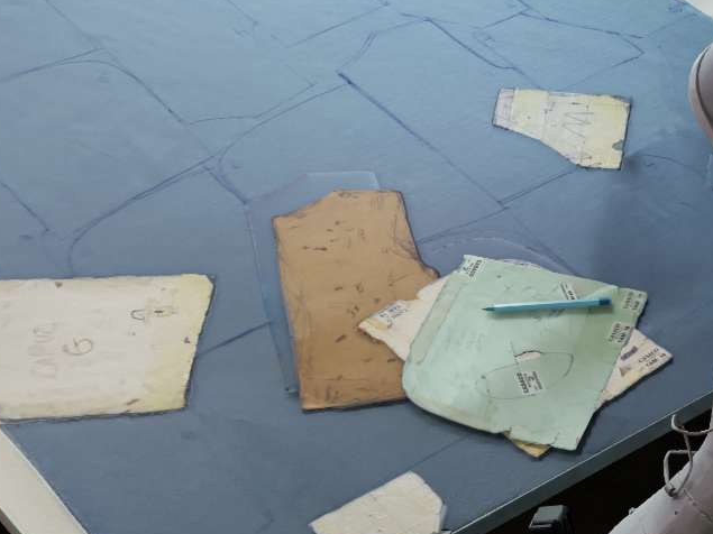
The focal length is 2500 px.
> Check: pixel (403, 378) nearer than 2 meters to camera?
no
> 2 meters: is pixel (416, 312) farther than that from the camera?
yes
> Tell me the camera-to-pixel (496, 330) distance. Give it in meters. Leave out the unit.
2.65
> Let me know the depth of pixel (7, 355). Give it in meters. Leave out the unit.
2.66
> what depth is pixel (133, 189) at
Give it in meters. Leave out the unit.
2.87
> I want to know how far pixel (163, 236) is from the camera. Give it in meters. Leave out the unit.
2.80
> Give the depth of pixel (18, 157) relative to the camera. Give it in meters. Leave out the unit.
2.93
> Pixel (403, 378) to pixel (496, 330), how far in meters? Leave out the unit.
0.12
